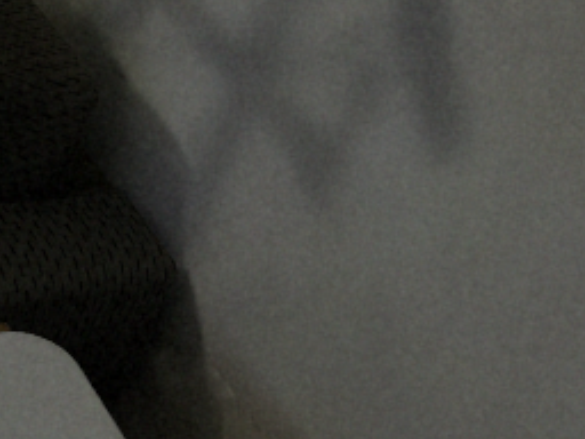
Q: From the camera, how far is the spot at pixel column 183, row 275 in metres? Digits only.
A: 0.869
Q: How far is the spot at pixel column 76, row 318 from me, looking through this camera in metres? Digits only.
A: 0.798
Q: How far does the camera sit from the spot at pixel column 270, row 369 in metres? Digits only.
A: 0.798
Q: Say the depth of the spot at pixel column 270, row 289. (in metres) Digits only.
A: 0.789
Q: If I'm looking through this camera, how far away is the spot at pixel column 42, row 53 in metres? Digits only.
A: 0.806
